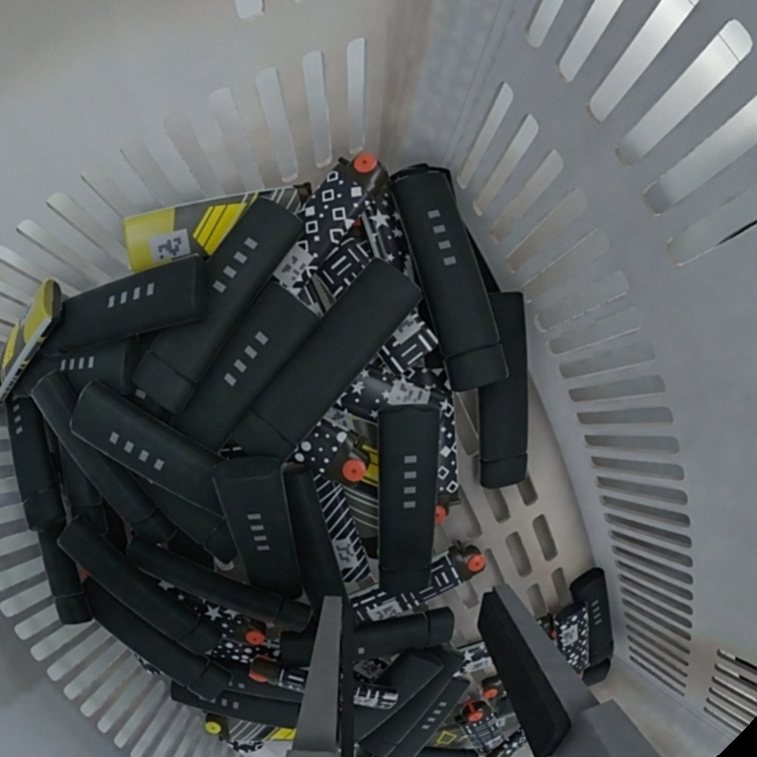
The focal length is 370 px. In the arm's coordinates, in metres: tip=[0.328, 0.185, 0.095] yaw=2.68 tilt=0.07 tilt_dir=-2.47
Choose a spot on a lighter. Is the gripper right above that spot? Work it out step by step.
Lighter: pixel (399, 541)
Where the gripper would land: (392, 533)
Error right in the picture ≈ 0.003 m
Error up in the picture ≈ -0.004 m
Picture right, in the arm's axes = (cos(yaw), sin(yaw)) = (cos(2.68), sin(2.68)) = (-0.895, 0.445)
Picture up, in the arm's axes = (-sin(yaw), cos(yaw)) = (-0.445, -0.895)
Move = error right * picture right + error up * picture up = 0.003 * (-0.895, 0.445) + (-0.004) * (-0.445, -0.895) = (-0.001, 0.005) m
Target = tip + move = (0.328, 0.185) + (-0.001, 0.005) = (0.327, 0.190) m
Distance to move = sqrt((-0.001)^2 + 0.005^2) = 0.005 m
Lined up (within 0.02 m)? 0.005 < 0.02, so yes
